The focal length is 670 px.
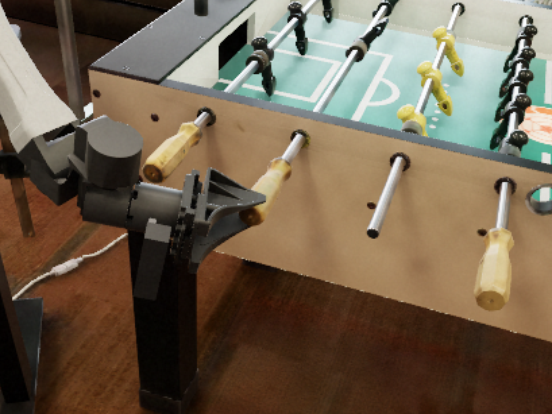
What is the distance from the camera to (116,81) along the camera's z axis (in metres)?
1.05

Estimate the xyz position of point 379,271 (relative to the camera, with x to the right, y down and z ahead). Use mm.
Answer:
(168, 105, 1076)

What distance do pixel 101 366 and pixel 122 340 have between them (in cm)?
9.5

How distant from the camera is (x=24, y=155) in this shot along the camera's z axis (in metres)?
0.78

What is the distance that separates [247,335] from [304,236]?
749 mm

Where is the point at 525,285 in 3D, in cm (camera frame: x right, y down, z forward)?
(37.8, 11.9, 99.9)

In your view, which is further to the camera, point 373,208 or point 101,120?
point 373,208

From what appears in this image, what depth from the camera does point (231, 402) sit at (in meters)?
1.58

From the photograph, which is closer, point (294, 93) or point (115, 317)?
point (294, 93)

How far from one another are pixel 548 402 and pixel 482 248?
2.842 ft

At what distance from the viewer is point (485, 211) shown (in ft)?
3.13

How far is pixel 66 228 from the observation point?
2.09 meters

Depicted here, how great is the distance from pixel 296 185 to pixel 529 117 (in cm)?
52.0

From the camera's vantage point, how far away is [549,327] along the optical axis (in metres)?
1.02

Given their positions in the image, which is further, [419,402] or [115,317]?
[115,317]

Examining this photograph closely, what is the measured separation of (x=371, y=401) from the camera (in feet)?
5.29

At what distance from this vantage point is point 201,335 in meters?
1.76
